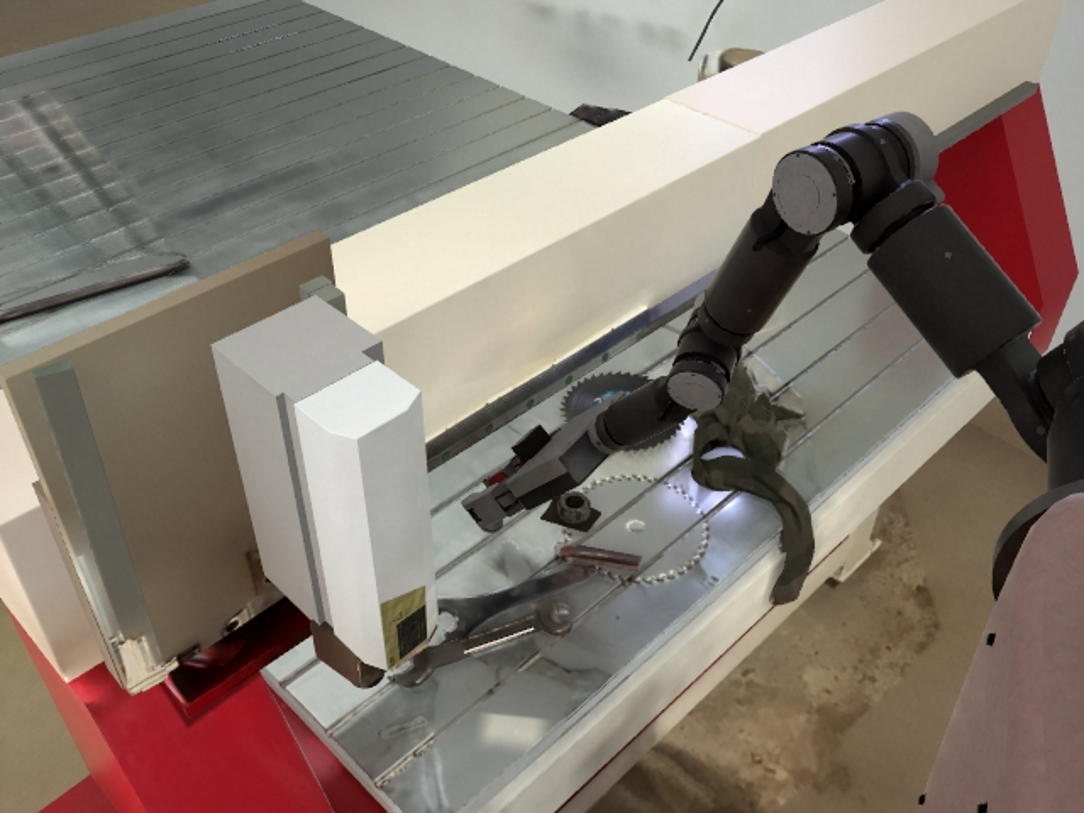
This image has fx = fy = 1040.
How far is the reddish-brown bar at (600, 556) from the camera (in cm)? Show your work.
Physical span ≈ 10.2 cm
Endpoints: (561, 550), (640, 563)
Span in the image = √((640 − 561)² + (563 − 550)²) = 80 px
Depth = focal length × physical span ÷ span in the image = 1040 × 10.2 ÷ 80 = 132.6 cm
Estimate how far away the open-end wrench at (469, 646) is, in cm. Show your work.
Physical span ≈ 19.0 cm
Endpoints: (408, 667), (557, 616)
Span in the image = √((557 − 408)² + (667 − 616)²) = 157 px
Depth = focal length × physical span ÷ span in the image = 1040 × 19.0 ÷ 157 = 125.9 cm
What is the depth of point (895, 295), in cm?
87.9
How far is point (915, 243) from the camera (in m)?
0.850
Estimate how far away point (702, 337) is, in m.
1.039
